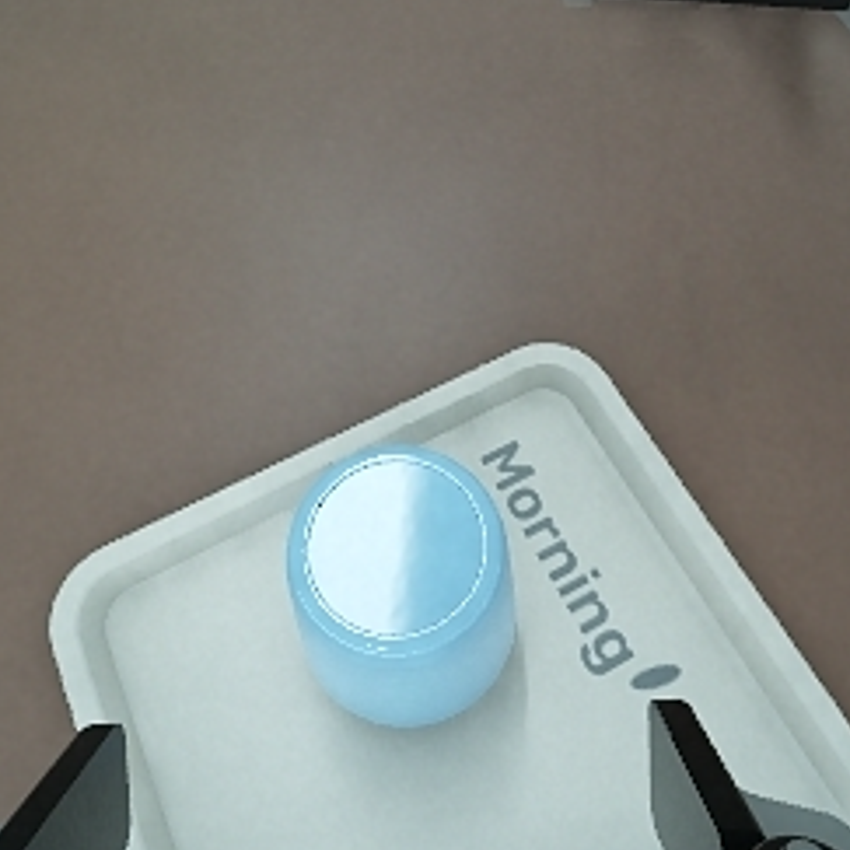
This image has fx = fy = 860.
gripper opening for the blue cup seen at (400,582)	56 millimeters
